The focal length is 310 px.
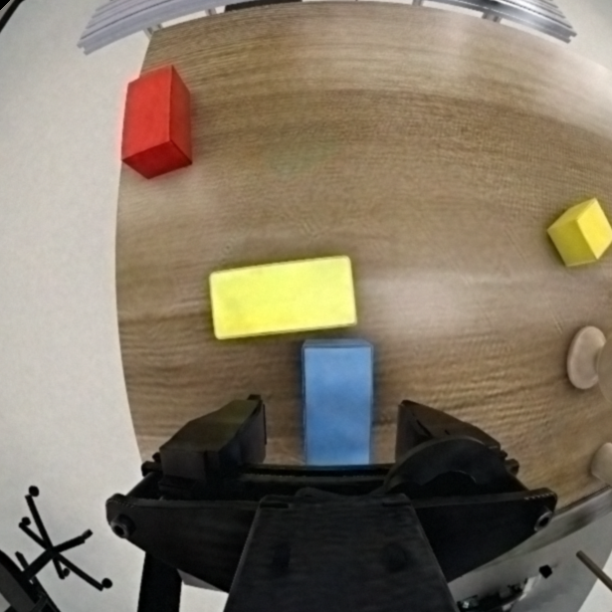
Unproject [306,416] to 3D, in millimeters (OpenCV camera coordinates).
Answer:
(0, 47, 126)

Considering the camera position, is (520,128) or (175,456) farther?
(520,128)

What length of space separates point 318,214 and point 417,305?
2.73 inches

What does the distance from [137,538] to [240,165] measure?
0.170 metres

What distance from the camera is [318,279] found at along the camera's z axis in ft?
0.419

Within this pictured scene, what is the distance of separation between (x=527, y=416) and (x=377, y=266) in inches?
5.23

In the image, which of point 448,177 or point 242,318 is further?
point 448,177

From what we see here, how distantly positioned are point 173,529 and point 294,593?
35 mm

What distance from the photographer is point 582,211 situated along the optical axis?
121 mm

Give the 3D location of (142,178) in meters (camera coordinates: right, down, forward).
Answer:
(-0.100, -0.079, 0.163)

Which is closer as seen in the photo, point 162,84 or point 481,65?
point 162,84

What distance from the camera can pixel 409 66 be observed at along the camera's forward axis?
0.155 meters

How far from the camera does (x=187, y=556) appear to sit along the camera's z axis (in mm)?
48

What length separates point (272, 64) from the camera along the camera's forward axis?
0.525 feet

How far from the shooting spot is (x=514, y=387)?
150 mm

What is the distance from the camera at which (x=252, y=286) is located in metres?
0.129

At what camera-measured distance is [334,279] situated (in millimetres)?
127
